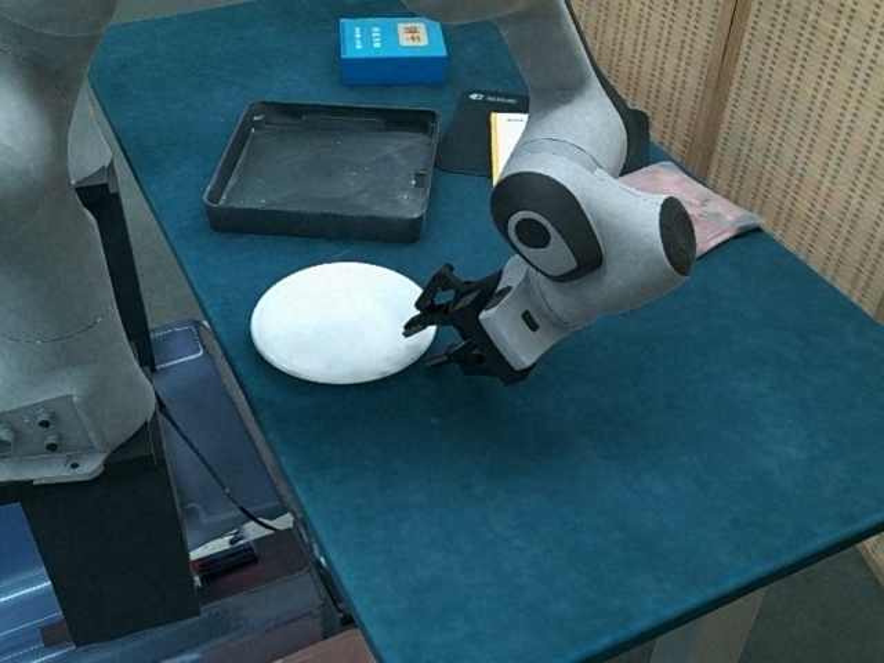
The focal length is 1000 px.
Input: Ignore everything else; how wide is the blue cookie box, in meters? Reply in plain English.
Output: I'd estimate 0.16 metres.
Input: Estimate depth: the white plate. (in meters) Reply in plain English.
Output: Roughly 1.17 metres.
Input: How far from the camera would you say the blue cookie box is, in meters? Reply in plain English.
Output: 1.60 metres from the camera.
